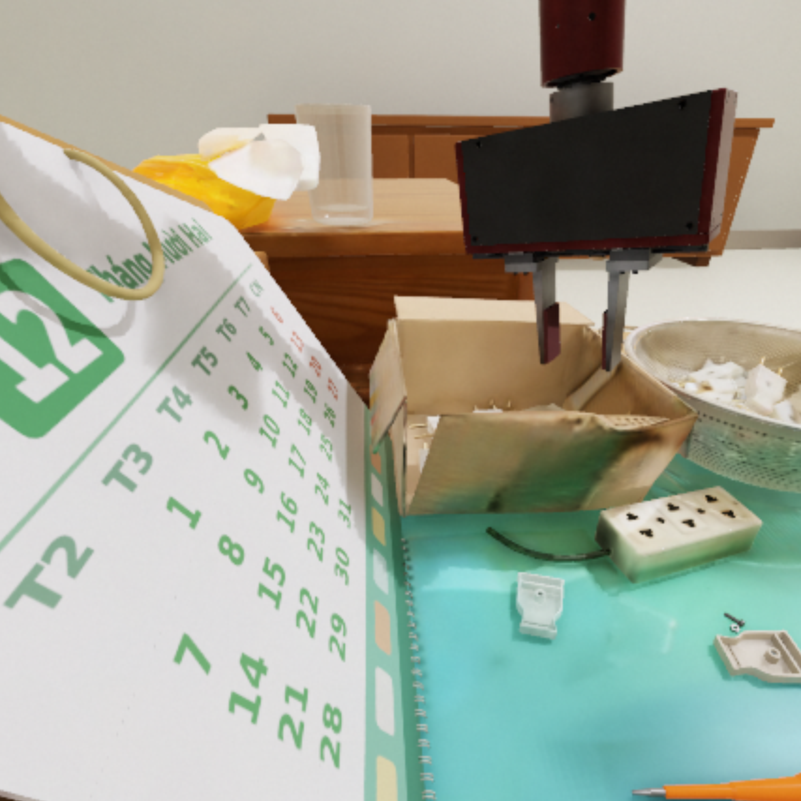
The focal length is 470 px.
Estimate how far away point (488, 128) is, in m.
1.90
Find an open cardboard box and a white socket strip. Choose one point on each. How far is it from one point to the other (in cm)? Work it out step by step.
Open cardboard box: at (501, 469), depth ≈ 32.8 cm
White socket strip: at (668, 548), depth ≈ 29.9 cm
Difference across the image ≈ 11.2 cm
Depth difference = 32.8 - 29.9 = 2.9 cm
Straight-line distance = sqrt(difference across the image^2 + depth difference^2) = sqrt(11.2^2 + 2.9^2) = 11.6 cm
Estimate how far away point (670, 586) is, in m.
0.31
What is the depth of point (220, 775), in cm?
12.6
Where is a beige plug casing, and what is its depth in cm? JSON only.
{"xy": [751, 653], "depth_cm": 26.4}
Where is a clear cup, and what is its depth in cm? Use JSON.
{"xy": [349, 196], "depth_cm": 50.2}
